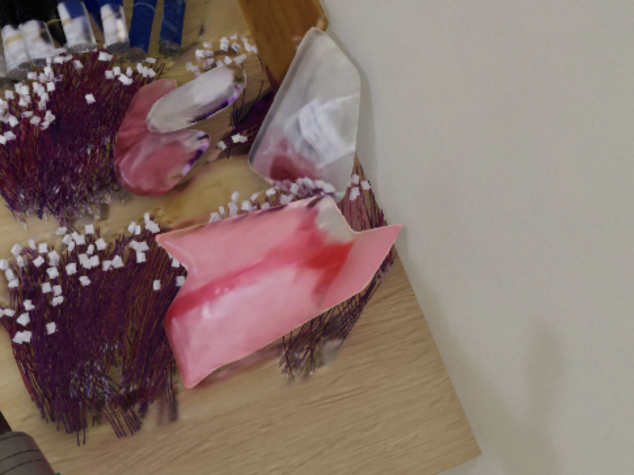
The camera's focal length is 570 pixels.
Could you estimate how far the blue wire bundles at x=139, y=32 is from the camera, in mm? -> The camera is 653 mm from the blue wire bundles at x=139, y=32.
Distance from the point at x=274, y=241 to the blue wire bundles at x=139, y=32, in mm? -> The distance is about 307 mm.
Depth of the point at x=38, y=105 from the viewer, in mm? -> 611 mm, roughly.
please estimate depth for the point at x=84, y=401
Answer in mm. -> The point at x=84, y=401 sits about 539 mm away.
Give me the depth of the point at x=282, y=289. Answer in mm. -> Looks like 572 mm.
